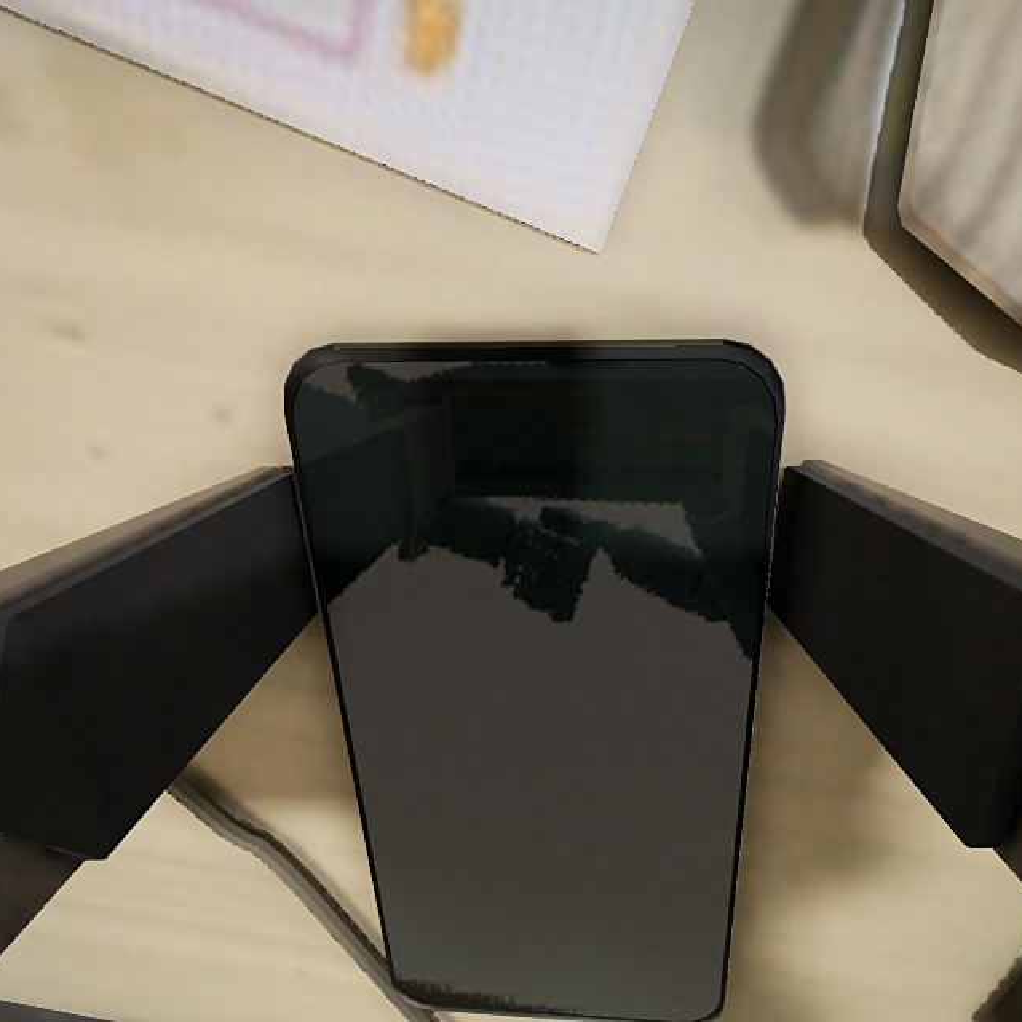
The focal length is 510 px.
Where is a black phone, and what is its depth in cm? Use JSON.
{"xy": [607, 591], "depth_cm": 9.2}
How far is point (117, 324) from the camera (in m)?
0.091
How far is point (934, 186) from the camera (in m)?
0.066
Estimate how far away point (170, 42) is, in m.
0.075
